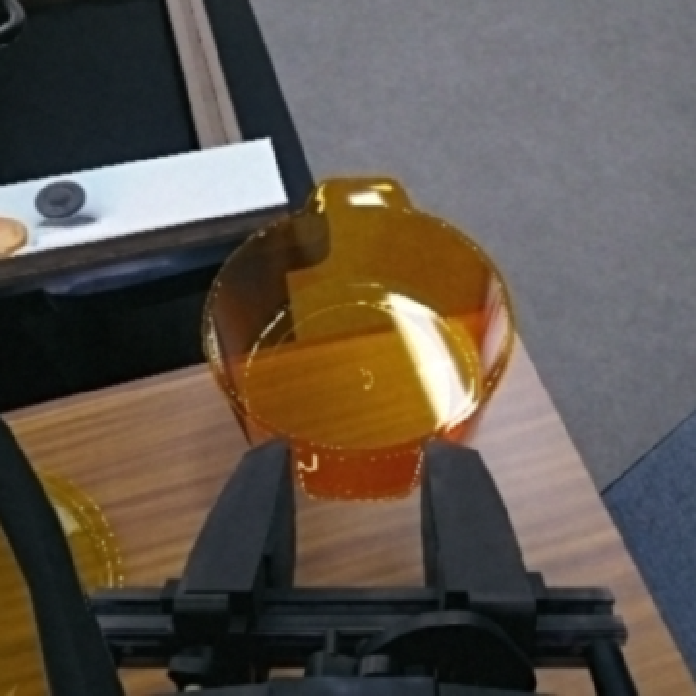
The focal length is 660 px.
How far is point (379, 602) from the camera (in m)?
0.127
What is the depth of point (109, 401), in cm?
21.5
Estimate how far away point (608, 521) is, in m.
0.194
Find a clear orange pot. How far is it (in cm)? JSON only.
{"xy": [374, 347], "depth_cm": 21.8}
